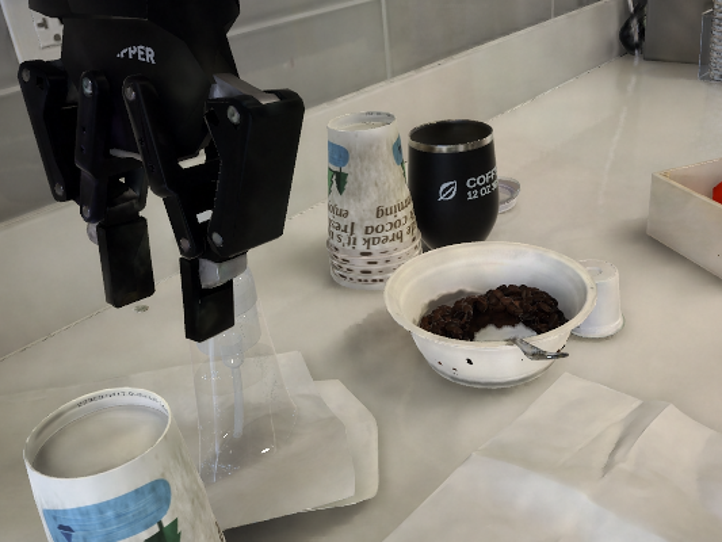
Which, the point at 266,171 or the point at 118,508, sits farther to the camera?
the point at 118,508

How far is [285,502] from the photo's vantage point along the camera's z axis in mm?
426

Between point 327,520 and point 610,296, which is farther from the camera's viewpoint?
point 610,296

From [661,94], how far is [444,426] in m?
0.84

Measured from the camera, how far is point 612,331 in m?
0.58

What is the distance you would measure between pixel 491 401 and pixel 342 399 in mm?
107

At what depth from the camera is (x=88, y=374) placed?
611 mm

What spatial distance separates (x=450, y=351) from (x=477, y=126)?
0.29 metres

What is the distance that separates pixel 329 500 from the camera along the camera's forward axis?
0.42 m

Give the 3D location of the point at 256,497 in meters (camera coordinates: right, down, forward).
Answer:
(-0.060, 0.130, 0.436)

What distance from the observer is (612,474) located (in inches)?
17.09

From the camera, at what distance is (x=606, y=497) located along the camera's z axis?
1.371 ft

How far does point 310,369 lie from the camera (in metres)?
0.58

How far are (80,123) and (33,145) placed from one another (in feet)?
1.24

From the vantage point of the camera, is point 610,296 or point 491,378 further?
point 610,296

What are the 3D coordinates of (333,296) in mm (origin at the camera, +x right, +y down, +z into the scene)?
(-24, 23, 684)

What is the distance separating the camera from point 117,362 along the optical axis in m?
0.62
